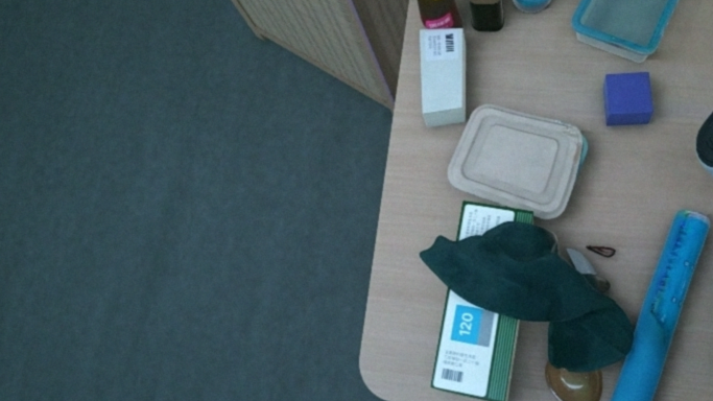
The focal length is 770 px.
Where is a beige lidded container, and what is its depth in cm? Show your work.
Pixel: (516, 166)
Opposite edges: (460, 137), (575, 178)
Span in pixels = √((575 - 460)² + (178 - 137)²) = 122 px
Physical span ≈ 16.5 cm
Depth = focal length × physical span / span in pixels = 770 × 16.5 / 122 = 104.1 cm
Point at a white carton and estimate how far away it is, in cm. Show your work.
Pixel: (446, 68)
Opposite edges: (442, 29), (445, 124)
Span in pixels = √((445 - 442)² + (124 - 29)²) = 95 px
Physical span ≈ 13.8 cm
Depth = focal length × physical span / span in pixels = 770 × 13.8 / 95 = 111.9 cm
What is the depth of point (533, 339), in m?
1.008
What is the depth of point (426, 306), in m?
1.045
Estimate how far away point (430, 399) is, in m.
1.004
